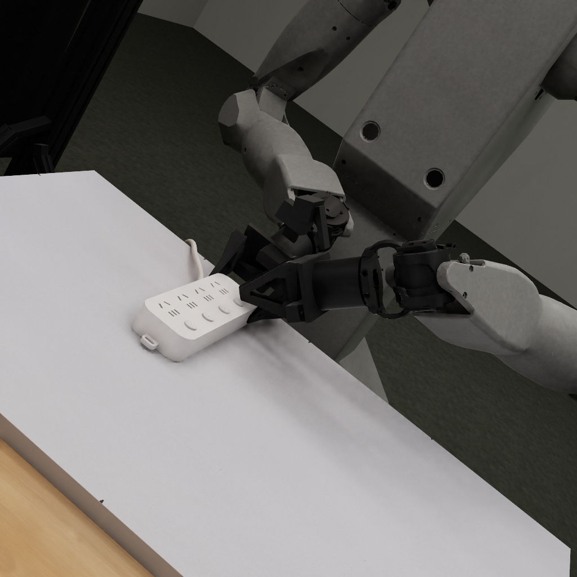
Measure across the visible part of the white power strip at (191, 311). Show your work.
Physical span ≈ 7.4 cm
Edge pixels: (178, 287), (209, 344)
Span in the image = √((209 - 178)² + (344 - 287)²) = 65 px
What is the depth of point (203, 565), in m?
0.612
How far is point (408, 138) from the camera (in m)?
1.189
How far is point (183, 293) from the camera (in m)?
0.900
